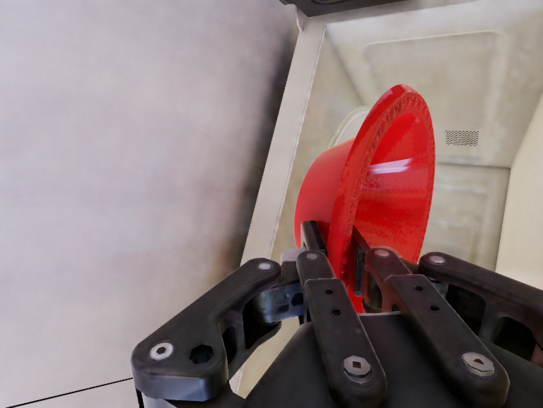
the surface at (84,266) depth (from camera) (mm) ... 227
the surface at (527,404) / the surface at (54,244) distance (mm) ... 237
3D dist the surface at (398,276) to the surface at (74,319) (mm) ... 222
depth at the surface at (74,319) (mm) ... 227
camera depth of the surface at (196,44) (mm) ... 283
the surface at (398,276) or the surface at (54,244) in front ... surface at (398,276)
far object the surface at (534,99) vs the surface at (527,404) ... surface at (534,99)
